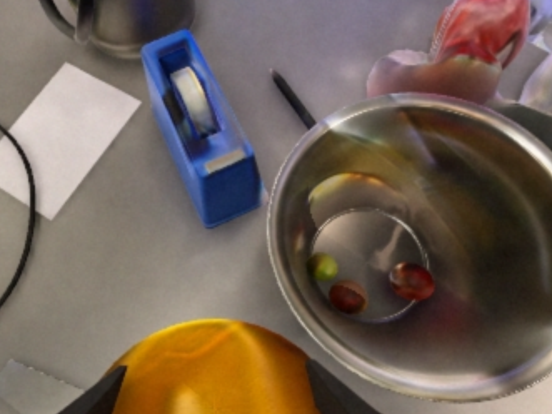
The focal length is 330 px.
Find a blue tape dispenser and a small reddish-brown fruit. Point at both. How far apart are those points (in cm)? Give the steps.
Blue tape dispenser: pixel (194, 122), depth ~ 24.2 cm
Small reddish-brown fruit: pixel (349, 301), depth ~ 24.9 cm
Offset in the image plane ~ 17.8 cm
Depth offset = 24.9 - 24.2 = 0.7 cm
Distance = sqrt(offset in the image plane**2 + depth offset**2) = sqrt(17.8**2 + 0.7**2) = 17.8 cm
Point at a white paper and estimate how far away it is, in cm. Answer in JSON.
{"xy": [89, 119], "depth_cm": 34.0}
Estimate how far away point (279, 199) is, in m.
0.194
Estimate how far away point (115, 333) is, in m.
0.282
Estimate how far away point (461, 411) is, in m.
0.250
